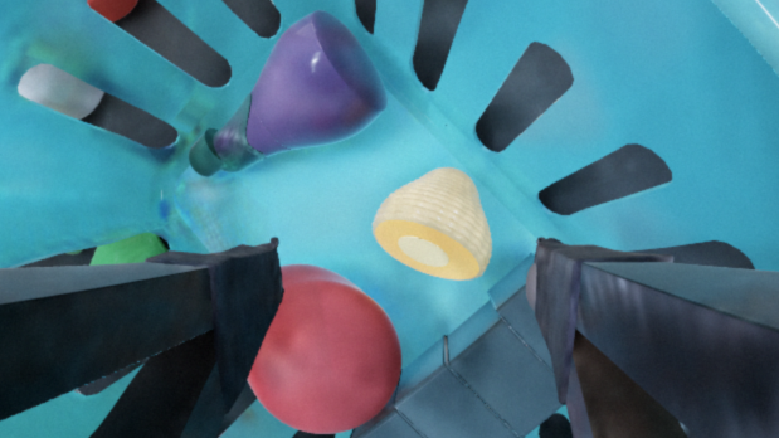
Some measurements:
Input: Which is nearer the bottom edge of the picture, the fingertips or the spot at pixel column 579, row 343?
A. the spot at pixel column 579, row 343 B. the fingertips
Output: A
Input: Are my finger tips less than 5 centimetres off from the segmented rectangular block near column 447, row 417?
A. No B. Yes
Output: A
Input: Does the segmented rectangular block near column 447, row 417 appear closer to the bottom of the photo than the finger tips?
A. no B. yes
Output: B
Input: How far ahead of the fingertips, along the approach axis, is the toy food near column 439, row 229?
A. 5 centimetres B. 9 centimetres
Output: A
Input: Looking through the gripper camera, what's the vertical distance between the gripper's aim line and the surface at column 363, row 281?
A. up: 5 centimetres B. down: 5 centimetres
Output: B
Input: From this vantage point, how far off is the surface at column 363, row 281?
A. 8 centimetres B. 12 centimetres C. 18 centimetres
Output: C
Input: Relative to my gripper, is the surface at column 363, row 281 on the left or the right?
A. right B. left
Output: B
